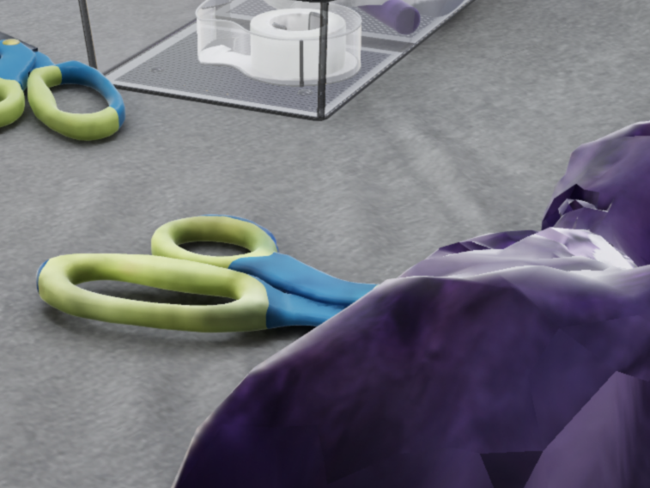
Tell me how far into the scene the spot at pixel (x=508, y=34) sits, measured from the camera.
Approximately 32.7 inches
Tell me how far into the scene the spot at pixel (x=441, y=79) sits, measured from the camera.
Approximately 30.4 inches
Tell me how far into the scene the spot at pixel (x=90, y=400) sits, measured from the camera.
Approximately 20.2 inches
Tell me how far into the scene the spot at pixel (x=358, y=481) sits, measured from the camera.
Approximately 14.0 inches
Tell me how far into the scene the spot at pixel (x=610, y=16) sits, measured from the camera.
Approximately 33.8 inches
